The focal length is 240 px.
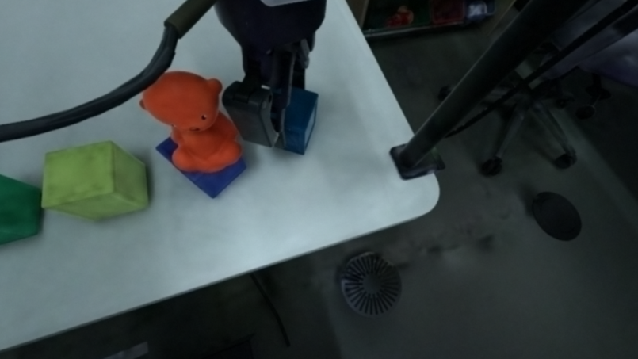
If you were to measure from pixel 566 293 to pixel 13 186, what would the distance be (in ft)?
4.639

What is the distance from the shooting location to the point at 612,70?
68.9 cm

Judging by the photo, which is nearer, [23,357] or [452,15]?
[23,357]

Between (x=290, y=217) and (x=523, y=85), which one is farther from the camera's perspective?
(x=290, y=217)

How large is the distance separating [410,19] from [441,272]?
1.158 meters

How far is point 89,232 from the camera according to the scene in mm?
252

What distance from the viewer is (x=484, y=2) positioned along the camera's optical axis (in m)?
1.271

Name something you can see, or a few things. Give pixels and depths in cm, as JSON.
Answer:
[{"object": "light green block", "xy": [67, 176], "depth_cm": 21.7}, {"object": "orange toy", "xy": [168, 101], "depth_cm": 16.9}, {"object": "chair", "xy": [621, 50], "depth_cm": 70.8}]

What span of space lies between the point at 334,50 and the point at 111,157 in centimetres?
31.8

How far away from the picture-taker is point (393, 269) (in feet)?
2.747

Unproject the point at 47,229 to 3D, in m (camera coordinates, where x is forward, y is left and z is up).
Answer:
(0.250, 0.275, -0.052)

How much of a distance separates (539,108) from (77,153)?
1.422 meters

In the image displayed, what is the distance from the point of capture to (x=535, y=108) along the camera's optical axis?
1007mm

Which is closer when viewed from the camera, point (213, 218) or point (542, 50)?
point (213, 218)

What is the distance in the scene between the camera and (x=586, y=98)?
123.3 cm

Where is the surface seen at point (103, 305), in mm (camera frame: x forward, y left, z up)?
(228, 201, -119)

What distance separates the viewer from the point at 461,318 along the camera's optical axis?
31.21 inches

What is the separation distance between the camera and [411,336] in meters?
0.764
